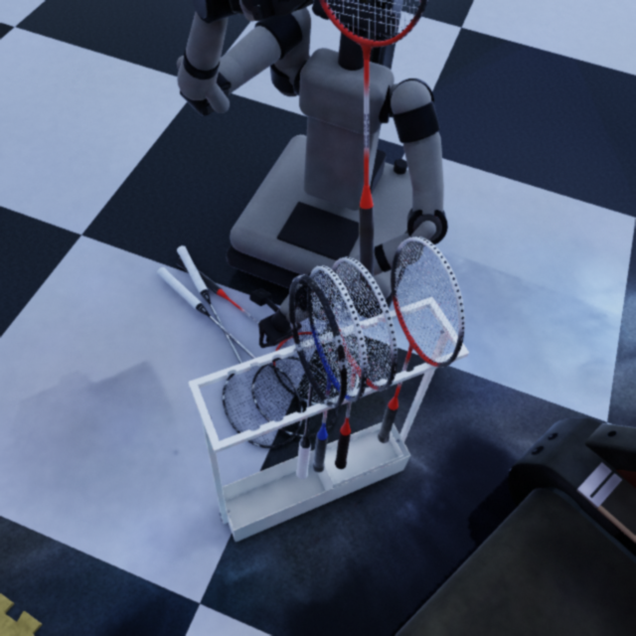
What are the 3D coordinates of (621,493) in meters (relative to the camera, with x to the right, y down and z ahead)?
(0.607, 0.351, 1.288)

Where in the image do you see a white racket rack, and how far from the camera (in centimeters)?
[272,491], 155.5 centimeters

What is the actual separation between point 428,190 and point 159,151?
3.767ft

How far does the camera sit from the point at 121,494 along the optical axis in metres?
1.53

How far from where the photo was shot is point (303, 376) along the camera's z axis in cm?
173.7

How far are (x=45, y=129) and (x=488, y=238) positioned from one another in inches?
60.30

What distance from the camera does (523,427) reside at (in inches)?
66.66

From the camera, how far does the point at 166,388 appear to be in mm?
1692

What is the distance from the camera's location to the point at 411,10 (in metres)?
2.73

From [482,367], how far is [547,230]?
591 millimetres

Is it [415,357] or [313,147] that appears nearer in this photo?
[313,147]

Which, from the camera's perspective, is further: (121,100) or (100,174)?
(121,100)

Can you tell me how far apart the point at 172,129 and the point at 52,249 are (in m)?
0.62

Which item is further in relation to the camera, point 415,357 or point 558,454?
point 415,357

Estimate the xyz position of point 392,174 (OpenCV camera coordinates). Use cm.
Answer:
(21.9, -42.5, 190.6)

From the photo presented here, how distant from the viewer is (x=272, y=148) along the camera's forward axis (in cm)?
221.6

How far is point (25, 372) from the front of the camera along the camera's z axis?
169.1 centimetres

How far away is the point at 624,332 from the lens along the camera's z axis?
188.3 cm
